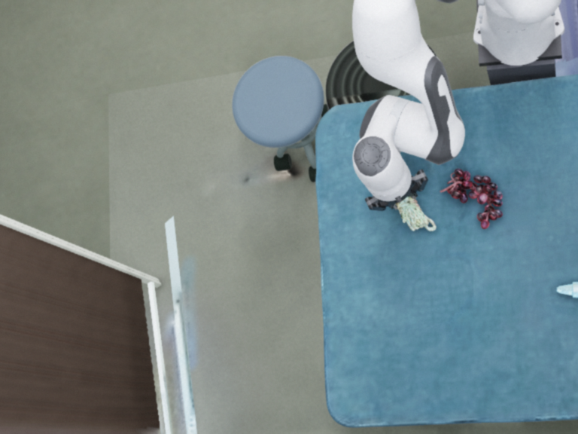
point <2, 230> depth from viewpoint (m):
2.18
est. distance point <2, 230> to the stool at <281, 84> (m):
0.86
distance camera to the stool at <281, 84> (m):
2.63
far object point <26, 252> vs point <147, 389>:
point <147, 389>
